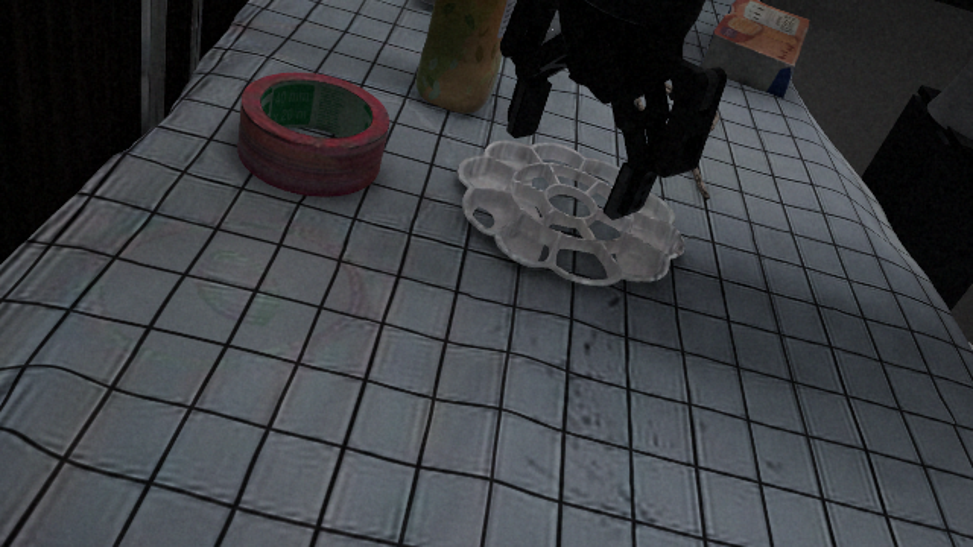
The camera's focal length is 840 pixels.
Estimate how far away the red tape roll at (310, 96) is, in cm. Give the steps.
Real size ≈ 9.9 cm
Edge pixels: (240, 122), (384, 146)
Size in the image = sqrt((384 - 240)^2 + (146 - 122)^2) = 146 px
Depth = focal length * real size / size in the image = 840 * 9.9 / 146 = 57.0 cm
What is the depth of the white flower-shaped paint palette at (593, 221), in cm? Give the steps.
Real size ≈ 17.7 cm
Edge pixels: (457, 176), (683, 252)
Size in the image = sqrt((683 - 457)^2 + (252 - 176)^2) = 238 px
Depth = focal length * real size / size in the image = 840 * 17.7 / 238 = 62.5 cm
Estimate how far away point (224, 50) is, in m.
0.711
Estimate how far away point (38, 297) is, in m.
0.448
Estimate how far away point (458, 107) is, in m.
0.714
